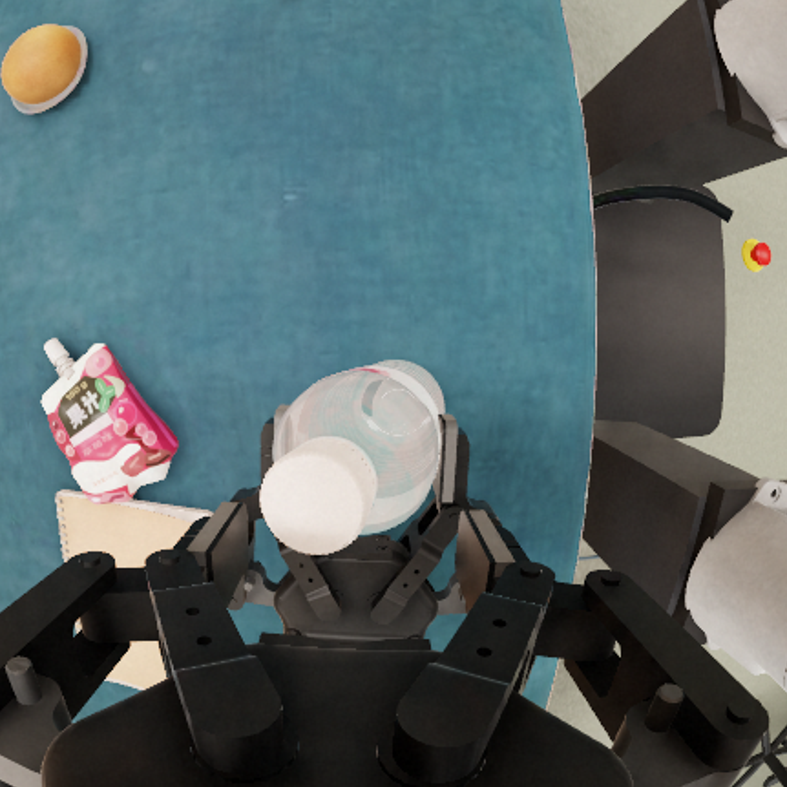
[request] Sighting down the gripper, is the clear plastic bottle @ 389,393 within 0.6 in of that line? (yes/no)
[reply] No
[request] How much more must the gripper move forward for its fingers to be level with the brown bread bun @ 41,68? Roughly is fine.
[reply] 7 in
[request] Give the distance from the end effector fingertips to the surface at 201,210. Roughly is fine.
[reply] 11 in
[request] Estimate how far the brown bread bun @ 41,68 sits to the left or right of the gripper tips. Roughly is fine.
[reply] Left 10 in
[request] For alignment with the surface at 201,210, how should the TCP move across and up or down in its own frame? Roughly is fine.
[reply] Left 5 in / up 6 in
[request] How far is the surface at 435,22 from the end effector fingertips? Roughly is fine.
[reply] 15 in
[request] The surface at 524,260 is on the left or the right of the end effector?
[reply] Right
